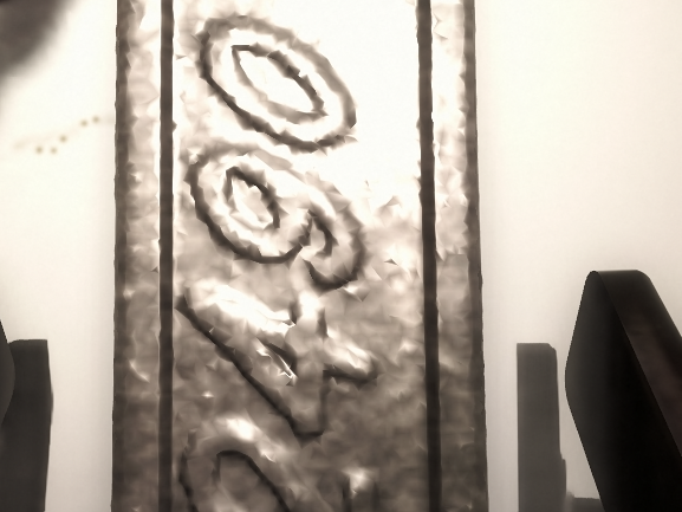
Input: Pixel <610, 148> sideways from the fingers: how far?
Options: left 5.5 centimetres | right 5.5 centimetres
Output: right 5.5 centimetres
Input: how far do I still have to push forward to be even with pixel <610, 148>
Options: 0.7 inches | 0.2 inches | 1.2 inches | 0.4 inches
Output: 1.2 inches
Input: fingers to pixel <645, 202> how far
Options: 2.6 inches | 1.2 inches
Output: 2.6 inches
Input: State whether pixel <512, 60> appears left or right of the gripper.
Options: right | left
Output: right
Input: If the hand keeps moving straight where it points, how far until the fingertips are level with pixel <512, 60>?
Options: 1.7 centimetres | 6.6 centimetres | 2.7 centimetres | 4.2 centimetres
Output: 4.2 centimetres
